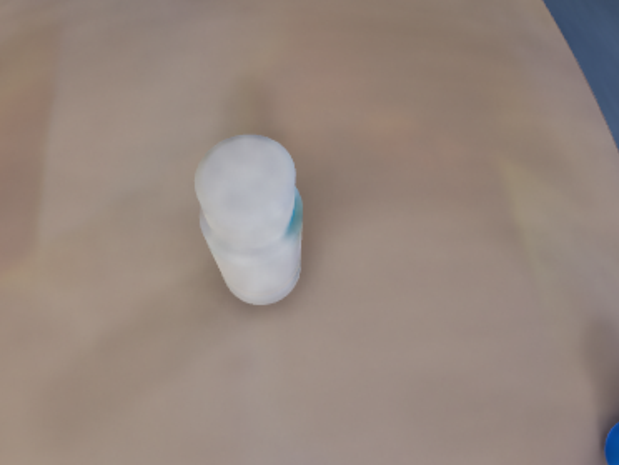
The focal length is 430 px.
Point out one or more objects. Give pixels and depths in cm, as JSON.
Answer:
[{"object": "small white tube", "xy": [267, 262], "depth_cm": 10.5}]

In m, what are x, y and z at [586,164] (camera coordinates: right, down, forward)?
(0.129, -0.037, 0.173)

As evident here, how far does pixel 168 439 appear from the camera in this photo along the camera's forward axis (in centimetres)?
12.1

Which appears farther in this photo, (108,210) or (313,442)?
(108,210)

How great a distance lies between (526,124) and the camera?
179 mm

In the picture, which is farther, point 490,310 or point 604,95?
point 604,95

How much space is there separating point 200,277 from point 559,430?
139 millimetres

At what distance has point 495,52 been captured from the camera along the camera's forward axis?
198 mm

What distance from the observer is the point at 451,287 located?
0.474 ft

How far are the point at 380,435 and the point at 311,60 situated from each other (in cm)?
15.6

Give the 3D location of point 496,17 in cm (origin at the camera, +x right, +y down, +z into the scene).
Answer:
(10.1, -12.9, 21.3)

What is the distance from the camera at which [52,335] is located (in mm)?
133

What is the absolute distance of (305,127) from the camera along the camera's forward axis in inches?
6.68

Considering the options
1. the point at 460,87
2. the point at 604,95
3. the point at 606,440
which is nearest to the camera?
the point at 606,440

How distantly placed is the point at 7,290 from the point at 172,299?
7.2 centimetres

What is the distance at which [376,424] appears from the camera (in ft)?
0.410

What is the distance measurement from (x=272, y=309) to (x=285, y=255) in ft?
0.122

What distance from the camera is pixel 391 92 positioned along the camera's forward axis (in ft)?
0.591
